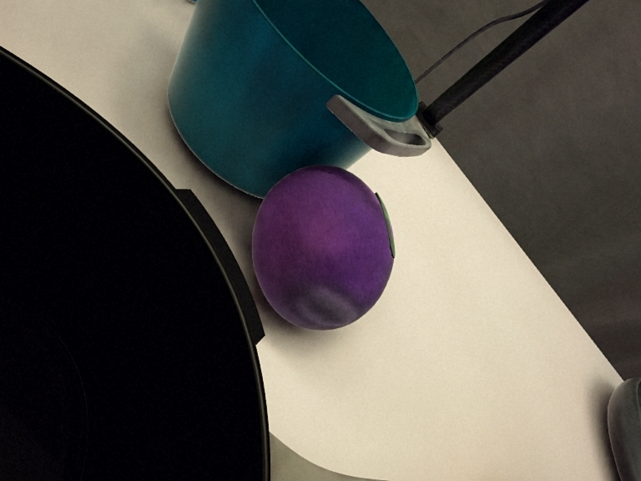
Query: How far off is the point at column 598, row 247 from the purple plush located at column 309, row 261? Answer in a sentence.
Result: The estimated distance from the point at column 598, row 247 to the purple plush located at column 309, row 261 is 0.974 m.
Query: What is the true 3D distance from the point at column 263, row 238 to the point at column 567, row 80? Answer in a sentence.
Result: A string stretched from the point at column 263, row 238 to the point at column 567, row 80 would measure 0.815 m.
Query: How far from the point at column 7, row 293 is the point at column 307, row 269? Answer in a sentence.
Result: The actual distance between the point at column 307, row 269 and the point at column 7, row 293 is close to 0.091 m.
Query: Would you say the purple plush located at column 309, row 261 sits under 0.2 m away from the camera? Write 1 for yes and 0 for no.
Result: 1
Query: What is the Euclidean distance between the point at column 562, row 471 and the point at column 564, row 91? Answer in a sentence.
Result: Taking depth into account, the point at column 562, row 471 and the point at column 564, row 91 are 0.718 m apart.
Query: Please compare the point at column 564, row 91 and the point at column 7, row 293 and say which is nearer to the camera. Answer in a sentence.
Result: When the point at column 564, row 91 and the point at column 7, row 293 are compared by distance to the camera, the closer is the point at column 7, row 293.
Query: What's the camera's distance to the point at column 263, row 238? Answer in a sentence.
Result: Along the camera's viewing axis, the point at column 263, row 238 is 0.136 m out.
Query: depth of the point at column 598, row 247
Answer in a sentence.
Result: The point at column 598, row 247 lies at roughly 0.815 m from the camera.
